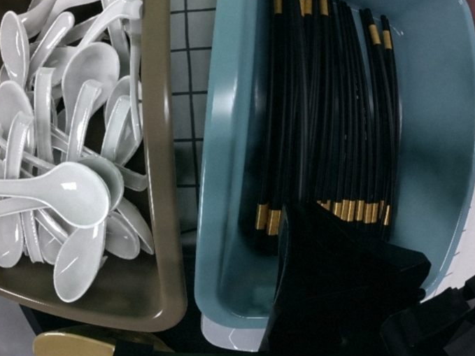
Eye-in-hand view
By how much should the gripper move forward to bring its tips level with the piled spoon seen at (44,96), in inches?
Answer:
1.7
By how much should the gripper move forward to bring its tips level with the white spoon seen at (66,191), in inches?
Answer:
0.8
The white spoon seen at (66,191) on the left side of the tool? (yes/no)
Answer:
yes
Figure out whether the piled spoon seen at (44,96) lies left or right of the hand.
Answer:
left
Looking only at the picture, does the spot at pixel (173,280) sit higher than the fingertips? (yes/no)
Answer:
no
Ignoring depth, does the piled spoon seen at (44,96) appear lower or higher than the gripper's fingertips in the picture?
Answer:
higher
